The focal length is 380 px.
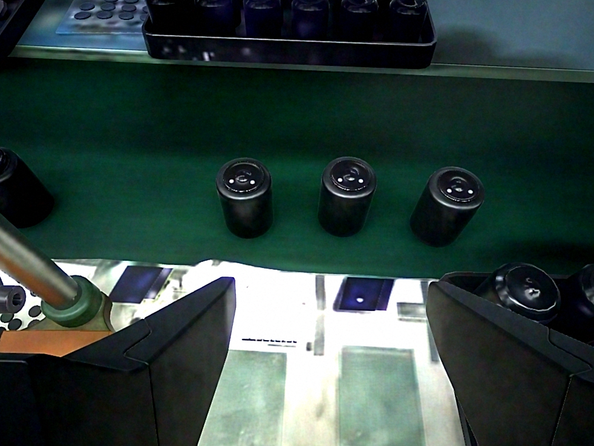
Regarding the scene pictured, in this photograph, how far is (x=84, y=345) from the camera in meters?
0.349

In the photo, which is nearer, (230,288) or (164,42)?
(230,288)

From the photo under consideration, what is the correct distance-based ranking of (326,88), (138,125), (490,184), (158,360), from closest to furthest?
(158,360), (490,184), (138,125), (326,88)

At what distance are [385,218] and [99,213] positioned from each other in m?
0.376

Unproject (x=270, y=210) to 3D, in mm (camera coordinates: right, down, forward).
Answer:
(-32, -15, 461)

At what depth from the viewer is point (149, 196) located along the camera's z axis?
1.685 ft

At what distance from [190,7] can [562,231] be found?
676 mm

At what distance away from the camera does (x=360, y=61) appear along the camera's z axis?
0.630 metres

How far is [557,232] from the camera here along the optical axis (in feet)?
1.625

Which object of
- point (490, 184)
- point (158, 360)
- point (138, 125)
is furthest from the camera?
point (138, 125)

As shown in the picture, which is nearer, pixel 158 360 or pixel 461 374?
pixel 158 360

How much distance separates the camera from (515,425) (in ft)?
0.234

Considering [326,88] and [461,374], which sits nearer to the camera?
[461,374]

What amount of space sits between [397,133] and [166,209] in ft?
1.180

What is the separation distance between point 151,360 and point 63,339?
0.359 metres

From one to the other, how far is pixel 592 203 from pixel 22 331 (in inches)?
27.30

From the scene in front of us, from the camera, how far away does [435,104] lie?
0.624m

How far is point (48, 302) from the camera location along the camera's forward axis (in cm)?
34.1

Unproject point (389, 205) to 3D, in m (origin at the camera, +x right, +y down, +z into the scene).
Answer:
(0.124, -0.024, 0.513)

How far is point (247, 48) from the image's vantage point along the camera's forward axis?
619 millimetres

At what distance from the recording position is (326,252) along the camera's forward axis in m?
0.473

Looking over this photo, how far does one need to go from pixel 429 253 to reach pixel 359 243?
8.8 centimetres

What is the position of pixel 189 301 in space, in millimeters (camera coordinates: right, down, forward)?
(-25, 18, 87)
